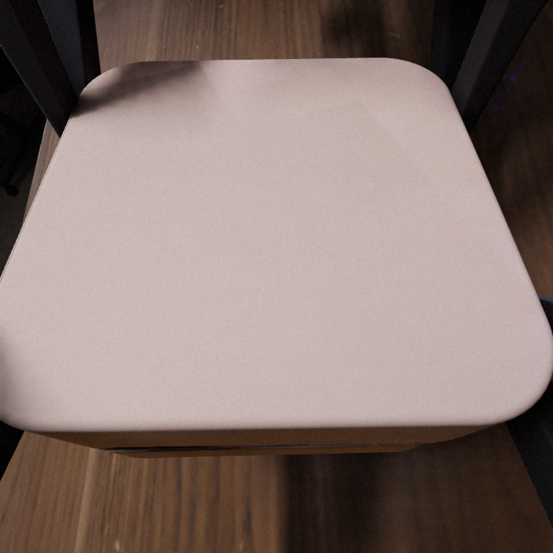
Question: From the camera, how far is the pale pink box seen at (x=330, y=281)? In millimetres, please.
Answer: 65mm

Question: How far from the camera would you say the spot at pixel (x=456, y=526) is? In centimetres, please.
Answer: 12.2cm

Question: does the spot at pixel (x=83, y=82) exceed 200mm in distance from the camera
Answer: nope

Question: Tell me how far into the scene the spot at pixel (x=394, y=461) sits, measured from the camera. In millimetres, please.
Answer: 135mm

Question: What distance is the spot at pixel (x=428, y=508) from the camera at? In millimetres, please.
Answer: 126mm

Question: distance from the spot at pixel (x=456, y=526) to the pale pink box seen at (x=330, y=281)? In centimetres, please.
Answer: 11.2cm

